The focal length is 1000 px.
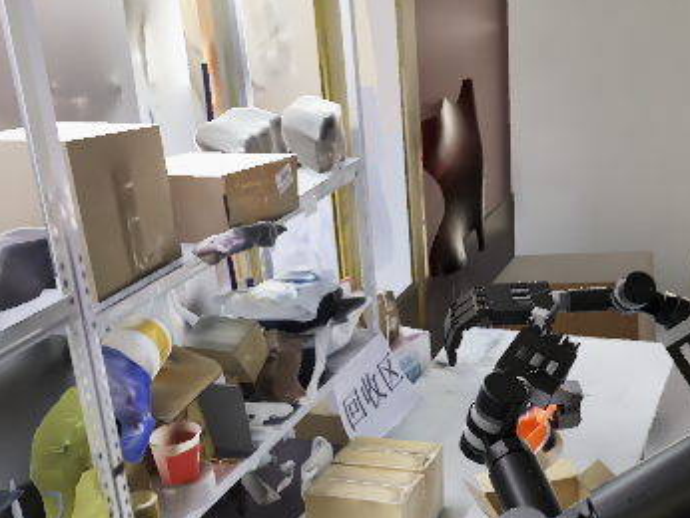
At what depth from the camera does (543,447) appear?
1.682 m

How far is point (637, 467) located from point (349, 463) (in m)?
0.856

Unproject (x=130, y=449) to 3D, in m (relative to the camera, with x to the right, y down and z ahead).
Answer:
(-0.349, 0.311, 1.642)

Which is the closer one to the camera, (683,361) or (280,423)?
(683,361)

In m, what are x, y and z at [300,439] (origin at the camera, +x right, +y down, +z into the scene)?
(-0.119, 0.479, 2.644)

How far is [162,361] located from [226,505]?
0.697 metres

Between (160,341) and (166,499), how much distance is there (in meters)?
0.276

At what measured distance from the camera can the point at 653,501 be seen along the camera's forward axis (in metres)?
1.122

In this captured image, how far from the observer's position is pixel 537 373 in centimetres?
162.1

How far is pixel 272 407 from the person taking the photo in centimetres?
200.4

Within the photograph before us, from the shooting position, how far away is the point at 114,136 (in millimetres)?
1523

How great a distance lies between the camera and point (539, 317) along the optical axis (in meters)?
2.007

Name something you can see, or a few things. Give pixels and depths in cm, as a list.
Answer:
- taped cardboard box (379,511): 180.4 cm
- recycling sign (387,403): 238.4 cm
- red paper cup (176,439): 178.7 cm

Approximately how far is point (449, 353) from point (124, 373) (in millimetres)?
715

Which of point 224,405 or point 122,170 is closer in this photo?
point 122,170

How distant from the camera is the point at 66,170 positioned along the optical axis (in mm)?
1444

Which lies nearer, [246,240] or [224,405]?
[246,240]

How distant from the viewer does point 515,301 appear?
2.071 m
